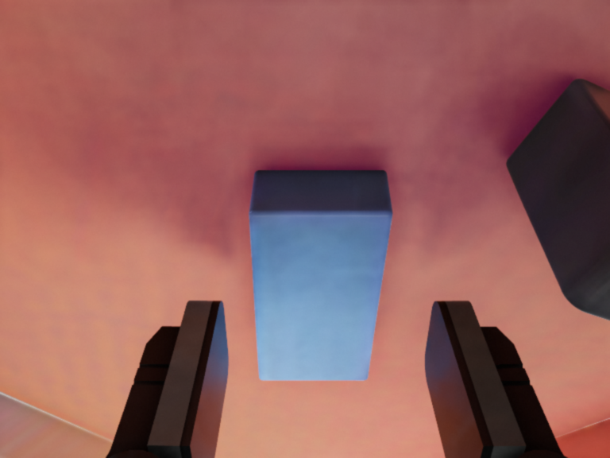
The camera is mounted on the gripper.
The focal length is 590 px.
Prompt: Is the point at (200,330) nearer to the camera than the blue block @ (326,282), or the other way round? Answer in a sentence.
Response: The point at (200,330) is in front.

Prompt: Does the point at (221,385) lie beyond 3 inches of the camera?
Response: yes

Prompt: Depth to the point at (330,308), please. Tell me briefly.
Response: Approximately 5.5 inches.

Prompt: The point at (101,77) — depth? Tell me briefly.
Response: Roughly 4.6 inches from the viewpoint.

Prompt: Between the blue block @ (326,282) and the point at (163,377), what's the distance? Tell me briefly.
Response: About 1.7 inches, straight-line.

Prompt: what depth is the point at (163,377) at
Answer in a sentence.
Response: It's roughly 4.2 inches from the lens.

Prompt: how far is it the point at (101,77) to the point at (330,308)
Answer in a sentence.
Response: It comes to 2.8 inches.

